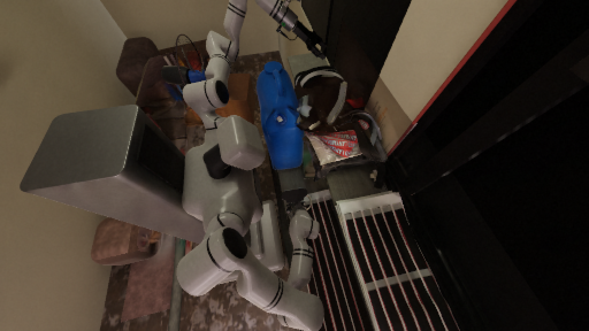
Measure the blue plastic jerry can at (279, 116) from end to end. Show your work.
Physical size ≈ 50.9 cm
Opposite edges: (269, 62), (290, 168)
Apparent size = √((290 - 269)² + (168 - 62)²) = 108 px
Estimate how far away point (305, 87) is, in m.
0.836
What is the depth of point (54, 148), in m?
0.346
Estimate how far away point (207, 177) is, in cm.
50.8
